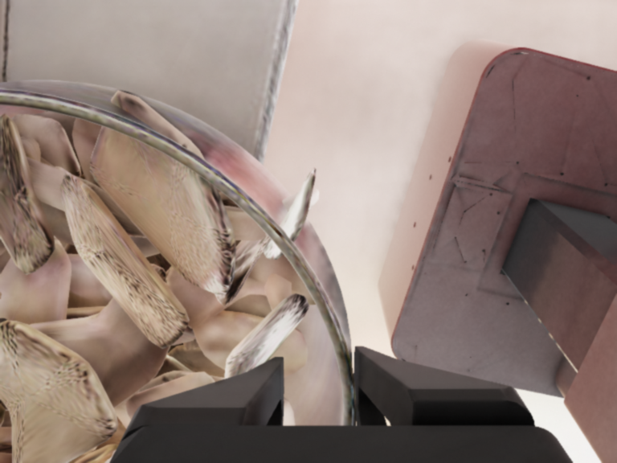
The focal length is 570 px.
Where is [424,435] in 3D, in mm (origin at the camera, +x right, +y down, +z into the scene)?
(18, 32, 89)

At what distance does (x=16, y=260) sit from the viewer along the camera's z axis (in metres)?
0.15

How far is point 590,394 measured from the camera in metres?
0.55

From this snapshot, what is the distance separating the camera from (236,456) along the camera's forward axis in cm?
8.6

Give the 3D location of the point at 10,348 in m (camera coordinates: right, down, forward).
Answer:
(-0.076, 0.030, 0.146)

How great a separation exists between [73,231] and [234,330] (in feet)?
0.19

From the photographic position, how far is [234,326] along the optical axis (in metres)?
0.18

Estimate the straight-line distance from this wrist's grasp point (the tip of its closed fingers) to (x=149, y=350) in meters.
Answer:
0.05

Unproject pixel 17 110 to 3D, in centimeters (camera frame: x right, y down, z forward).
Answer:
(-9.7, -4.0, 19.0)

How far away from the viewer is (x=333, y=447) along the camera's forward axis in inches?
3.45

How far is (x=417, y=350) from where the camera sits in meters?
0.90

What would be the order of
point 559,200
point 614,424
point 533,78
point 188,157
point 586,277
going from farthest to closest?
point 559,200 → point 533,78 → point 586,277 → point 614,424 → point 188,157

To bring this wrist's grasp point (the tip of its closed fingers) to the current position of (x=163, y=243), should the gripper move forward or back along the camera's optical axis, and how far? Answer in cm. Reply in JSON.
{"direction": "back", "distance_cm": 2.2}

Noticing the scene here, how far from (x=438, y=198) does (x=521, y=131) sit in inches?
5.56

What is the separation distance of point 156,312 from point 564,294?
2.045 feet

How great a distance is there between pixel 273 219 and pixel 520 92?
0.70 metres

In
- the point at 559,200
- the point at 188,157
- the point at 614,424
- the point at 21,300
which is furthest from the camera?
the point at 559,200

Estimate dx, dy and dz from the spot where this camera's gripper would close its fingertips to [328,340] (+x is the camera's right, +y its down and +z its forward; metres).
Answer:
(0.004, -0.002, 0.039)

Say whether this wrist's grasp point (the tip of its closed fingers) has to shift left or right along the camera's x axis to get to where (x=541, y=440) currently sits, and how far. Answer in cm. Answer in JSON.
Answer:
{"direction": "right", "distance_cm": 3.2}

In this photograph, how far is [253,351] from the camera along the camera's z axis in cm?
16.2

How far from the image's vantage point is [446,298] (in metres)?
0.86

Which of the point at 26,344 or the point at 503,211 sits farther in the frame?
the point at 503,211

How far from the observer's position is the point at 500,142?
0.78 meters

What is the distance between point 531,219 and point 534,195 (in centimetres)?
4.0

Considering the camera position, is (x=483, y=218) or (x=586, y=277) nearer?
(x=586, y=277)

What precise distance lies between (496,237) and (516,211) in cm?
4.7

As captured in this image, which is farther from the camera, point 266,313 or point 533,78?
point 533,78
